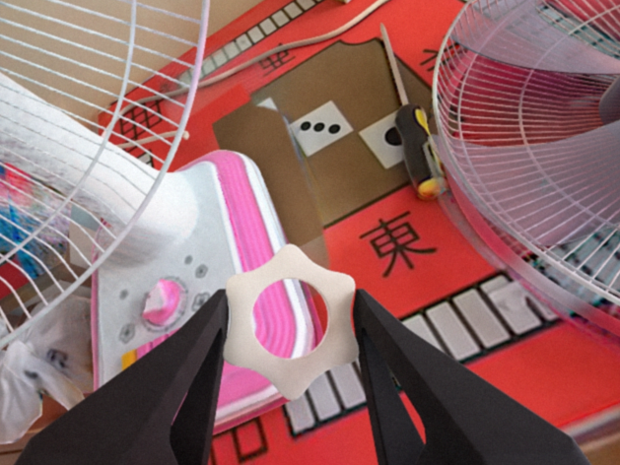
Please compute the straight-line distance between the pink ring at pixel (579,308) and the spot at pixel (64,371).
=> 60 cm
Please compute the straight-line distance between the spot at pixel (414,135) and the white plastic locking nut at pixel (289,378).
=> 27 cm
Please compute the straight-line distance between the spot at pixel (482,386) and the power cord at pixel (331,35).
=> 49 cm
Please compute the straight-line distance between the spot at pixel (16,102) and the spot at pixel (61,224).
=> 42 cm
